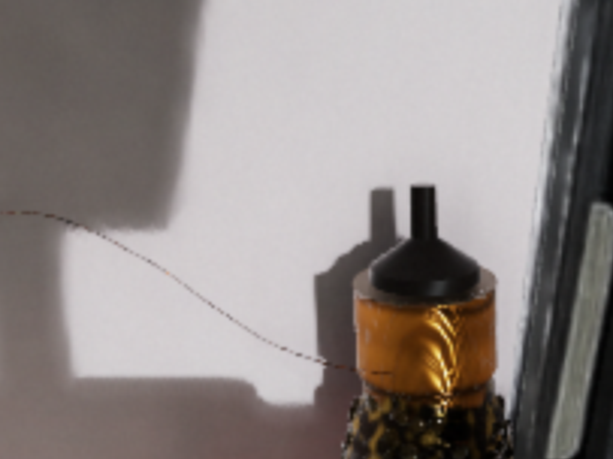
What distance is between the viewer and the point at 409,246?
0.105 metres

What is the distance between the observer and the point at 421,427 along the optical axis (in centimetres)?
10.2

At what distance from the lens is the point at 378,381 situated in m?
0.105

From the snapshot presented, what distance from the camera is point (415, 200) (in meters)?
0.104

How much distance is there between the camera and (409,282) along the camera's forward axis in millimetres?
101

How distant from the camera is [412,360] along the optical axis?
10.0 cm

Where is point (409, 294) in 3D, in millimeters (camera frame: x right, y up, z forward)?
(16, -9, 101)

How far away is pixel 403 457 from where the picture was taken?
0.336 ft

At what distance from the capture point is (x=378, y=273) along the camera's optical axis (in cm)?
10.5

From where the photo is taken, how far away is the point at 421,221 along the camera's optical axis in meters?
0.105
